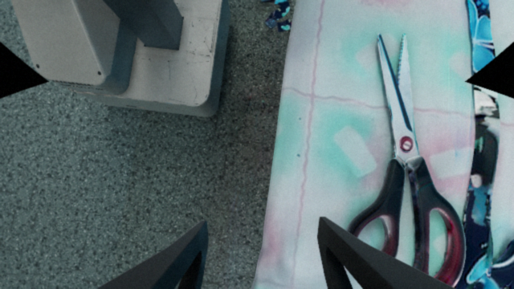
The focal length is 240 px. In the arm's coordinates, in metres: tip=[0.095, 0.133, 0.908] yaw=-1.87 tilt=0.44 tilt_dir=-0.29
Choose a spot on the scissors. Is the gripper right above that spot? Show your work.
Scissors: at (454, 265)
Where the gripper would land: (257, 171)
Gap right in the picture ≈ 0.143 m
Gap up in the picture ≈ -0.041 m
Picture right, in the arm's axes = (cos(yaw), sin(yaw)) = (cos(-1.87), sin(-1.87)) = (-0.295, -0.956)
Picture up, in the arm's axes = (-sin(yaw), cos(yaw)) = (0.956, -0.295)
Move = gap right × picture right + gap up × picture up = 0.143 × (-0.295, -0.956) + (-0.041) × (0.956, -0.295) = (-0.081, -0.125) m
New position = tip + move = (0.095, 0.133) + (-0.081, -0.125) = (0.014, 0.008) m
Distance to move = √((-0.081)² + (-0.125)²) = 0.149 m
Lined up (within 0.02 m)? 0.149 ≥ 0.02, so no
